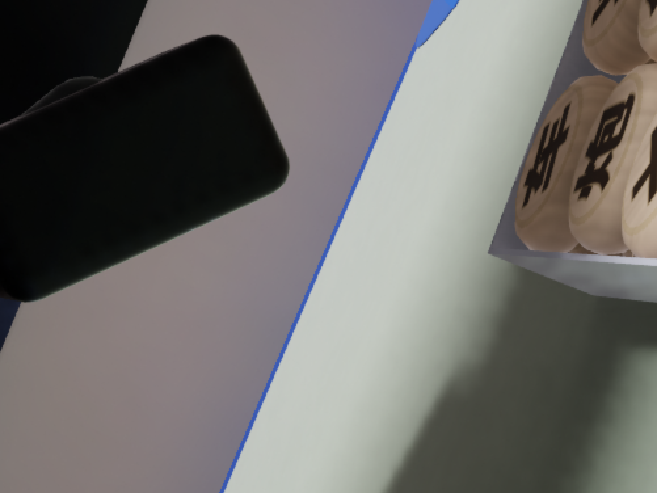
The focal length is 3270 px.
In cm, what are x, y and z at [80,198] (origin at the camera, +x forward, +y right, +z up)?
(43.0, -3.2, 0.6)

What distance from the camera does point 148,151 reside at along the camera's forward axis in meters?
0.43

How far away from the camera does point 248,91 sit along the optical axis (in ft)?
1.43

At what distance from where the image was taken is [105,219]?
0.43 meters

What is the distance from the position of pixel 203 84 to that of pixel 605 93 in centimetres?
6.0

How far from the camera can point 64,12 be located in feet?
2.21

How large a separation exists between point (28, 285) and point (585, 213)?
0.243 feet

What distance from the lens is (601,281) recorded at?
449 millimetres

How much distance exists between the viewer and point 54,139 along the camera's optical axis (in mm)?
429

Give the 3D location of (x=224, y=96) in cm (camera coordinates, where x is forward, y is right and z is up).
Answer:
(43.3, -1.4, 2.0)

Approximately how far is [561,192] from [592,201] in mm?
20

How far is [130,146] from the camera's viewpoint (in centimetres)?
43.1

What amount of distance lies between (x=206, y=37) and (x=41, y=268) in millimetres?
38

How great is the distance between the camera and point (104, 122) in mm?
430

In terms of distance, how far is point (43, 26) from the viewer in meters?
0.68

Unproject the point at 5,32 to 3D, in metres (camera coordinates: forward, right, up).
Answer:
(0.674, -0.066, 0.044)
